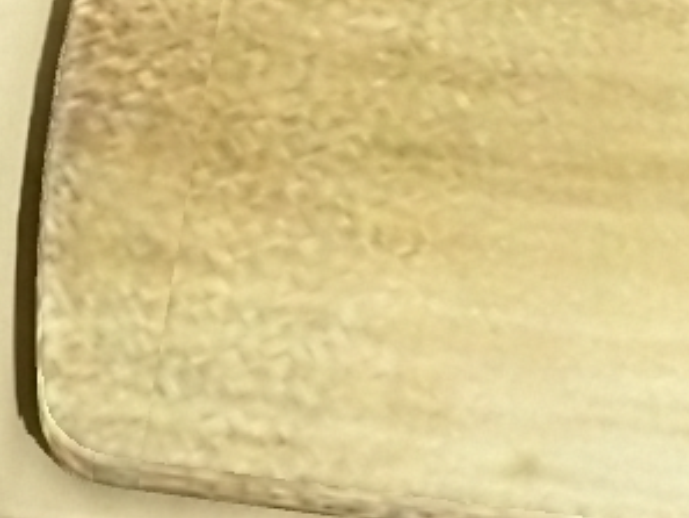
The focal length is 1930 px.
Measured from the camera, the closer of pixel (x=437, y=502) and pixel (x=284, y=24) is pixel (x=437, y=502).
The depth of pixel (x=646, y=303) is 0.496m.
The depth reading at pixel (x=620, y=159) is 0.522m.
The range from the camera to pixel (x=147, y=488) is 0.465m.
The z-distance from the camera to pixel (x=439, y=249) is 0.498m.
